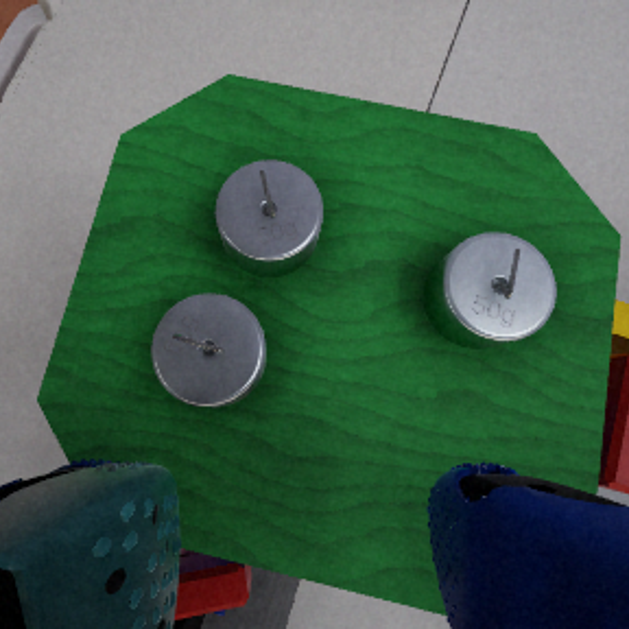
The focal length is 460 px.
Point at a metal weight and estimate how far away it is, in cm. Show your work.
Location: (461, 302)
Endpoints: (473, 236), (504, 344)
Size in the image = sqrt((504 - 473)^2 + (344 - 236)^2) = 112 px
Physical size ≈ 2.4 cm
Distance = focal length * physical size / size in the image = 460 * 2.4 / 112 = 9.9 cm
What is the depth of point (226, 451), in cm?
10.8
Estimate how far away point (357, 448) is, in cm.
10.8
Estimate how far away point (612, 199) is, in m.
0.27
